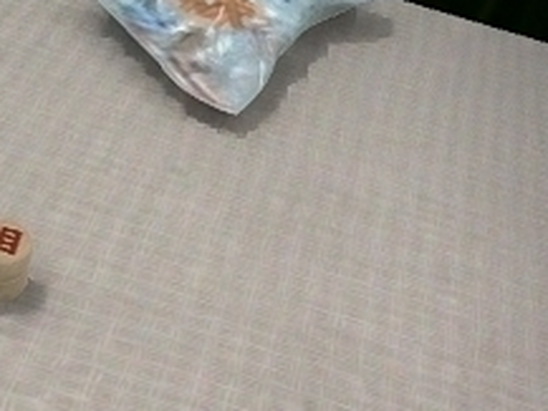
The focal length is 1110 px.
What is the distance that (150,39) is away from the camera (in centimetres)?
51.7

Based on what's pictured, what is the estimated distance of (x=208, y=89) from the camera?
1.648 feet

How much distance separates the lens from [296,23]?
0.548 metres

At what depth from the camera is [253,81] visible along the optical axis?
1.680 ft

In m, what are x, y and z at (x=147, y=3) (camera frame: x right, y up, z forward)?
(-0.062, 0.098, 0.537)

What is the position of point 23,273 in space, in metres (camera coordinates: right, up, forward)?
(-0.087, -0.024, 0.381)

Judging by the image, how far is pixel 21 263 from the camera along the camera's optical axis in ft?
1.221

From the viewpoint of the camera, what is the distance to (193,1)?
1.749ft

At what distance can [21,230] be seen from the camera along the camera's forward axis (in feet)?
1.250

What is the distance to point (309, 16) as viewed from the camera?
1.846 feet

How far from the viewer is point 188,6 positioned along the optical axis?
53.2 cm

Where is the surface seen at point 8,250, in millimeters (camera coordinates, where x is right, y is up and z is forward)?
(-90, -15, 371)

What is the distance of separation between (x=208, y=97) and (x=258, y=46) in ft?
0.135
